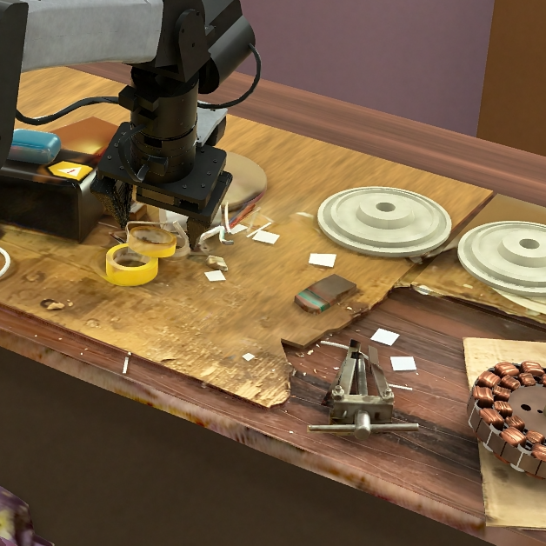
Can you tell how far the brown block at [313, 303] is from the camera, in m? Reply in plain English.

The camera depth at the brown block at [313, 303] is 1.272 meters.

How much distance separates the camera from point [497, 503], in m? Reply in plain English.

Point [497, 503] has a depth from the camera of 1.066 meters.

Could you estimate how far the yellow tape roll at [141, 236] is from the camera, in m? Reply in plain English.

From where the picture was taken, the yellow tape roll at [141, 236] is about 1.339 meters away.

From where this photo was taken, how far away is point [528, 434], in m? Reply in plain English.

Along the camera's viewing axis, point [528, 434] is 1.078 meters out.

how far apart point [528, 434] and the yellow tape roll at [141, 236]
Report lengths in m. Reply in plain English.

Going straight from point [528, 434] to the yellow tape roll at [141, 236] covers 0.445 meters.

